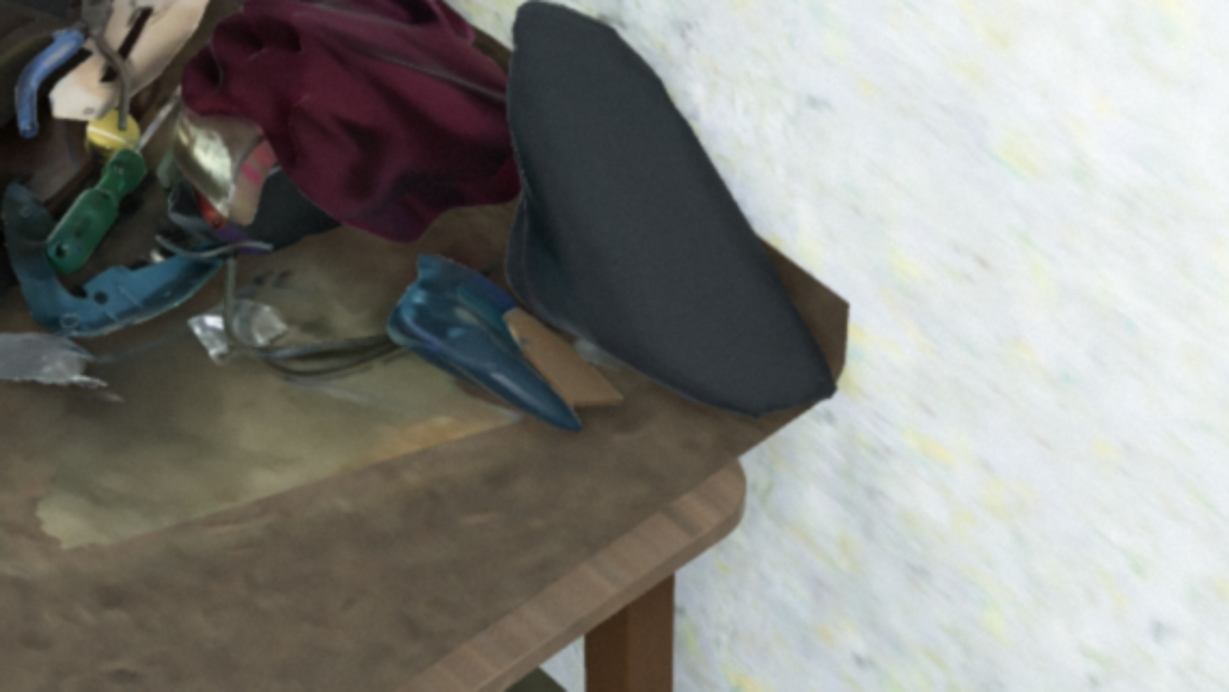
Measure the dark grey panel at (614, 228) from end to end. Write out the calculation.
Real size ≈ 24.8 cm
Edge pixels: (511, 58), (723, 409)
Size in the image = √((723 - 511)² + (409 - 58)²) = 410 px
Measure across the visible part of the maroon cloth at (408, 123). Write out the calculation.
Real size ≈ 20.7 cm
Edge pixels: (245, 0), (510, 201)
Size in the image = √((510 - 245)² + (201 - 0)²) = 333 px
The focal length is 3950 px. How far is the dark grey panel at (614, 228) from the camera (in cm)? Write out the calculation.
Distance = focal length × real size / size in the image = 3950 × 24.8 / 410 = 238.9 cm
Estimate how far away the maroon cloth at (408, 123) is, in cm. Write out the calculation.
Distance = focal length × real size / size in the image = 3950 × 20.7 / 333 = 245.5 cm
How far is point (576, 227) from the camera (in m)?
2.381
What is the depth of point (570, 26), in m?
2.395
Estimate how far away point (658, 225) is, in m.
2.384
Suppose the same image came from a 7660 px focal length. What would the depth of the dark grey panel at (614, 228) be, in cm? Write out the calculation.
Distance = focal length × real size / size in the image = 7660 × 24.8 / 410 = 463.3 cm
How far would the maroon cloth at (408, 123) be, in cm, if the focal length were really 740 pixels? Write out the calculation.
Distance = focal length × real size / size in the image = 740 × 20.7 / 333 = 46.0 cm
